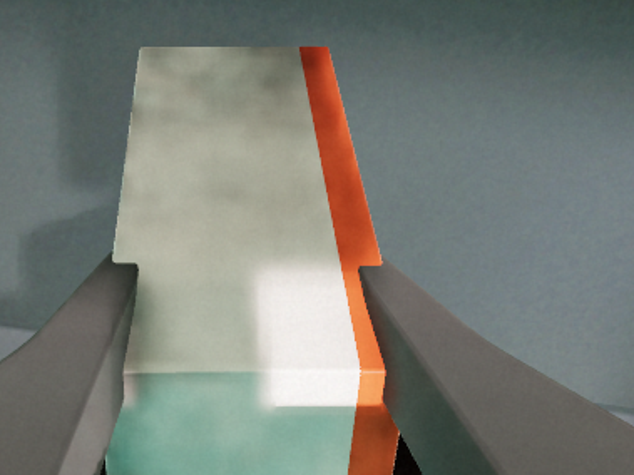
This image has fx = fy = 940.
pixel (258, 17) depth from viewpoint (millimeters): 187
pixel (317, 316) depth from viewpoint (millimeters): 98
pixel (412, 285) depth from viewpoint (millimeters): 99
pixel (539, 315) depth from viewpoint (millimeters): 245
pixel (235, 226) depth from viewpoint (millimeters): 110
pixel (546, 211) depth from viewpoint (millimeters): 225
